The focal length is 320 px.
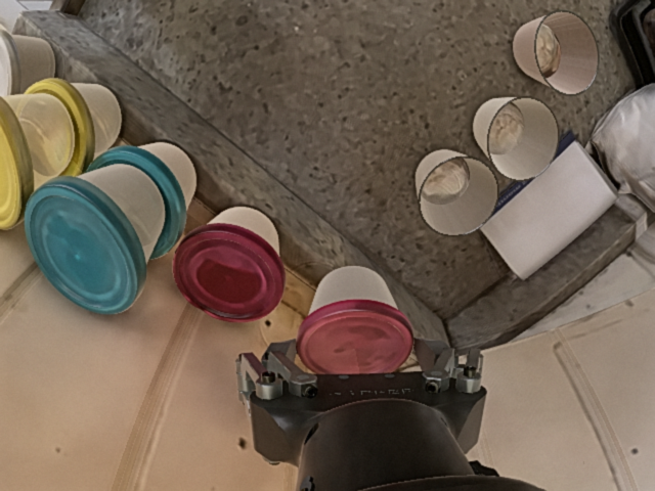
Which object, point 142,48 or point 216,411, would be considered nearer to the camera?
point 216,411

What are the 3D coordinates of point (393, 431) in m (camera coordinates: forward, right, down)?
(0.067, 0.016, 0.044)

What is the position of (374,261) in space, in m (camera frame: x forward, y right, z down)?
(0.362, 0.053, 0.018)

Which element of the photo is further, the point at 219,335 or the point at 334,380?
the point at 219,335

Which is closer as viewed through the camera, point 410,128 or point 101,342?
point 101,342

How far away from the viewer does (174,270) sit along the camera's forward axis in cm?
20.6

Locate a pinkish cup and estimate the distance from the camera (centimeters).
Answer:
(541,52), 21.8 centimeters

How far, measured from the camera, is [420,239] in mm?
346

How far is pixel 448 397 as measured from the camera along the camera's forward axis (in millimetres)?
105

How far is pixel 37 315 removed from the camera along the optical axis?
4.92 inches

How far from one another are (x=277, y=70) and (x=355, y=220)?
168 mm

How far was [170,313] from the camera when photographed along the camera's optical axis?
202mm

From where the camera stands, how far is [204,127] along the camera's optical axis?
26.4cm

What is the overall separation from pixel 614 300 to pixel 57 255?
1.554 feet

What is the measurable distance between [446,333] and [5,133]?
0.461 m

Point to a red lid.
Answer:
(353,350)

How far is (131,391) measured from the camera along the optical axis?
0.479ft

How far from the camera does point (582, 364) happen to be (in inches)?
7.76

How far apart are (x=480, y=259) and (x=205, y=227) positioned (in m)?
0.311
